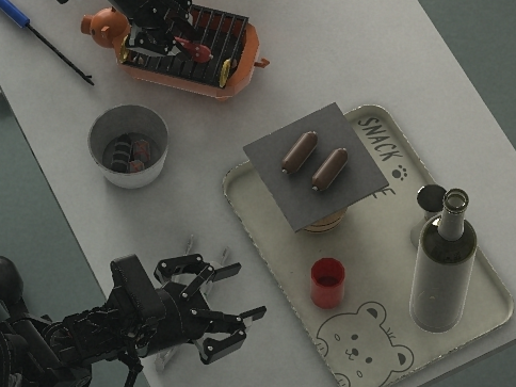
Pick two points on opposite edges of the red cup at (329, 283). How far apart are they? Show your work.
True size ≈ 4.4 cm
Edges: (310, 283), (344, 283)
Size in the image = 344 - 310 = 34 px
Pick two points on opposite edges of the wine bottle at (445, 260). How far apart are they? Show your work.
True size ≈ 6.9 cm
Edges: (416, 254), (472, 266)
Size in the image = √((472 - 416)² + (266 - 254)²) = 57 px
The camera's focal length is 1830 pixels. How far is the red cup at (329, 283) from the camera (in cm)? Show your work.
Distance = focal length · true size / size in the image = 1830 · 4.4 / 34 = 236.8 cm
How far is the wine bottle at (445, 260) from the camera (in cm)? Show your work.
Distance = focal length · true size / size in the image = 1830 · 6.9 / 57 = 221.5 cm
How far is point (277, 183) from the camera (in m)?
2.372
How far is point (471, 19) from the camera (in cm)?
352.4
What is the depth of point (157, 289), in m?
2.206
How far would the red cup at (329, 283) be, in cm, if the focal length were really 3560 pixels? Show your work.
Distance = focal length · true size / size in the image = 3560 · 4.4 / 34 = 460.7 cm
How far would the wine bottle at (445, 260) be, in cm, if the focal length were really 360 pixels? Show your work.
Distance = focal length · true size / size in the image = 360 · 6.9 / 57 = 43.6 cm
